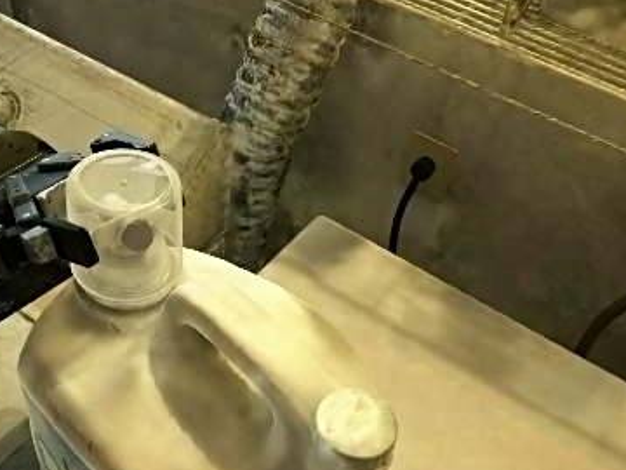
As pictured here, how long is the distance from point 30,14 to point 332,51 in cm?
72.1

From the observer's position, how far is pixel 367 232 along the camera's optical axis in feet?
3.652

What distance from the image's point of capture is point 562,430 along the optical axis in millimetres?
624

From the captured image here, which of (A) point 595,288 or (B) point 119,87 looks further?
(A) point 595,288

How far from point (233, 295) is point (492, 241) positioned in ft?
2.372

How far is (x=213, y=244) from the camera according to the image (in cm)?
84.2

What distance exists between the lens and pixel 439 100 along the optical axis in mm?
926

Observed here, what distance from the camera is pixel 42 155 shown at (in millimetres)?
447

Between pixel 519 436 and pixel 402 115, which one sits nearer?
pixel 519 436

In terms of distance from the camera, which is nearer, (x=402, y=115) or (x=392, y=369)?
(x=392, y=369)

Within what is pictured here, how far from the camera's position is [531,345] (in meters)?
0.689

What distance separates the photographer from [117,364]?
14.22 inches

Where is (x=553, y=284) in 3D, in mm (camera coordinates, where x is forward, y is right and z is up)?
(985, 331, -71)

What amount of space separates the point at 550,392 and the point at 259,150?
1.426 feet

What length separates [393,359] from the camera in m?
0.649

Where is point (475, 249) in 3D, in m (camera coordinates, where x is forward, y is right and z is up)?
(1.022, 0.233, -0.024)

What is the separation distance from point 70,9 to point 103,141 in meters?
0.863
